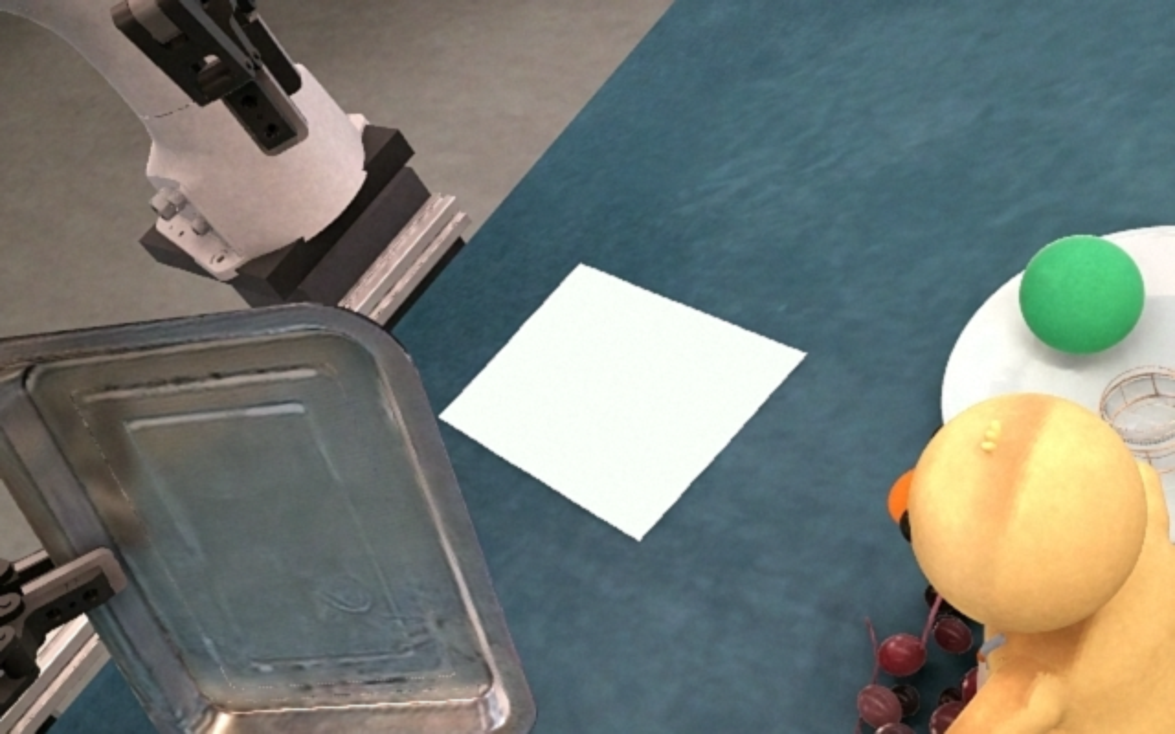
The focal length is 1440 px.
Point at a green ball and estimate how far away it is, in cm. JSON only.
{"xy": [1063, 287], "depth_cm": 70.8}
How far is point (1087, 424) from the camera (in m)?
0.493
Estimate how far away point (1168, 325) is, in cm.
73.2
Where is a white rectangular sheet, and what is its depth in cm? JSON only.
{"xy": [603, 424], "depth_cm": 87.6}
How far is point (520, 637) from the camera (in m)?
0.796
